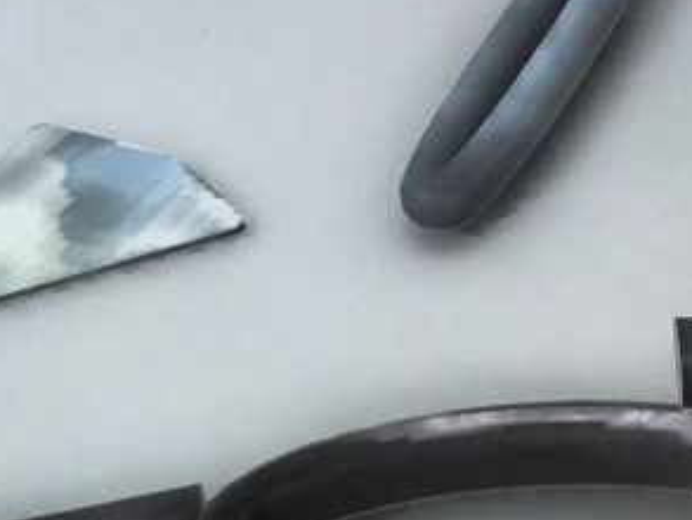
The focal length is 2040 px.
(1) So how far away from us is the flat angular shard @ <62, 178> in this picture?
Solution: Roughly 14.3 in.
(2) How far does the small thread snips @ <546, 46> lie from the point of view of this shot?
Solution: The depth is 13.6 in.
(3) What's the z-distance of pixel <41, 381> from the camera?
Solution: It's 12.5 in away.
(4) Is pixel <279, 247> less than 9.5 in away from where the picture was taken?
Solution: No.
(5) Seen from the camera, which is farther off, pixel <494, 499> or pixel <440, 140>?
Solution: Pixel <440, 140> sits farther back.
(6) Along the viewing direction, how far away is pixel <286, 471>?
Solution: Approximately 10.5 in.
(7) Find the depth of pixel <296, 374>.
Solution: The camera is 12.0 in from pixel <296, 374>.
